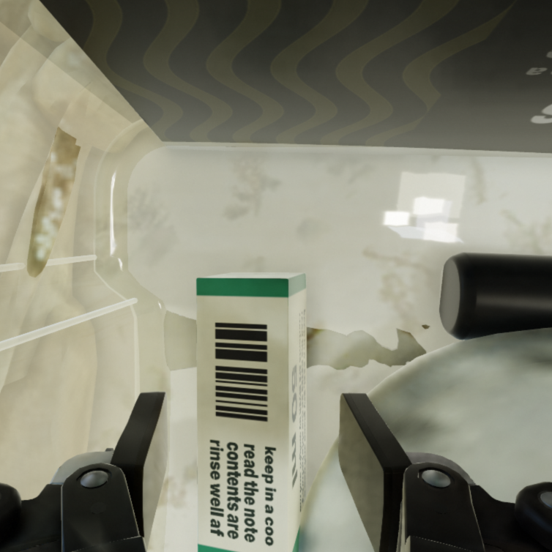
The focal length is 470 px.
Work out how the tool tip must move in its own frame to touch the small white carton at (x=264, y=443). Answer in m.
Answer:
right by 0.005 metres, then down by 0.015 metres, then forward by 0.013 metres
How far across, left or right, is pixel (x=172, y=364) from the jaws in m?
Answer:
left by 0.031 metres
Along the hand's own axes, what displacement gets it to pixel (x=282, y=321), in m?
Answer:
right by 0.011 metres, then up by 0.025 metres, then forward by 0.018 metres
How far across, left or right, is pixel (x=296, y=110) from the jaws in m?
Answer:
right by 0.014 metres
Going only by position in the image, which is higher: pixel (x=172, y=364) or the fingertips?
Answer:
pixel (x=172, y=364)
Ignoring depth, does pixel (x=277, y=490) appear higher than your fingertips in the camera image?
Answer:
no
